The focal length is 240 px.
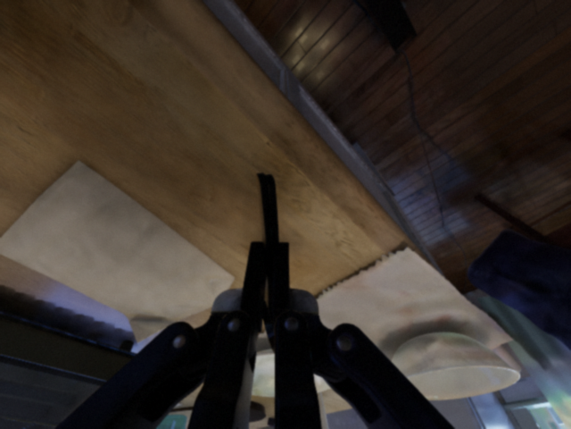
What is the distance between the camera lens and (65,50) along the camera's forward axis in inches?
4.43

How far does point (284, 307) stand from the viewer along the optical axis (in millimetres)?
92

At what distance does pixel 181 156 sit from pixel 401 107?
1080 millimetres

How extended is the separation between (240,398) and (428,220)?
1543 millimetres

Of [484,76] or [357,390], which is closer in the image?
[357,390]

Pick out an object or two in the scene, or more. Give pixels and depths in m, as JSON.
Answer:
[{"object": "white bowl", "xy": [433, 364], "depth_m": 0.242}, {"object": "white napkin", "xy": [61, 232], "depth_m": 0.184}, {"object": "black utensil", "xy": [270, 180], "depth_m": 0.098}]

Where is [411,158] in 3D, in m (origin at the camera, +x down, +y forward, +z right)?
(-0.266, 1.124, 0.602)

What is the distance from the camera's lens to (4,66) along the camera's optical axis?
117 millimetres

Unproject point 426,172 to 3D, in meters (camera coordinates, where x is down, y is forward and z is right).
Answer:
(-0.210, 1.169, 0.697)

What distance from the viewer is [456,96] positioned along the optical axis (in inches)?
37.58

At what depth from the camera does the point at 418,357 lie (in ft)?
0.843

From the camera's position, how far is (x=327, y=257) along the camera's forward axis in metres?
0.206

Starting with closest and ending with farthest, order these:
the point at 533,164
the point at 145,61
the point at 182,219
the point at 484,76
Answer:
1. the point at 145,61
2. the point at 182,219
3. the point at 484,76
4. the point at 533,164

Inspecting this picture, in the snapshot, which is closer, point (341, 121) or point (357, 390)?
point (357, 390)

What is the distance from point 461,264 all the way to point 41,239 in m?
2.013

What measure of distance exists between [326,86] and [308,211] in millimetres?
923

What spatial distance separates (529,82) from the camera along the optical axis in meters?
0.925

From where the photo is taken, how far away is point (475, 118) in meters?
1.009
